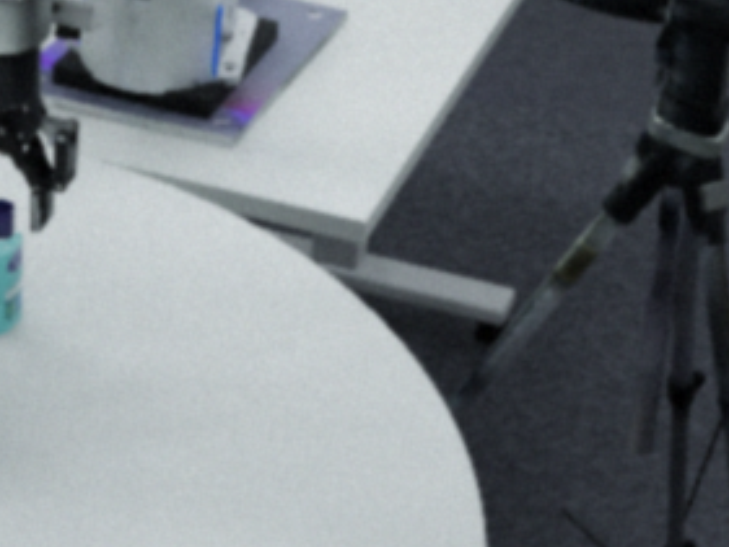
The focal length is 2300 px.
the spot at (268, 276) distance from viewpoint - 7 ft.
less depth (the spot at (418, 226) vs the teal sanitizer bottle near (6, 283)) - The teal sanitizer bottle near (6, 283).
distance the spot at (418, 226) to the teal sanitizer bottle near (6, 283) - 6 ft.
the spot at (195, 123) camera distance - 8 ft.
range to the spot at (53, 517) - 6 ft.
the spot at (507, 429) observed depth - 10 ft.
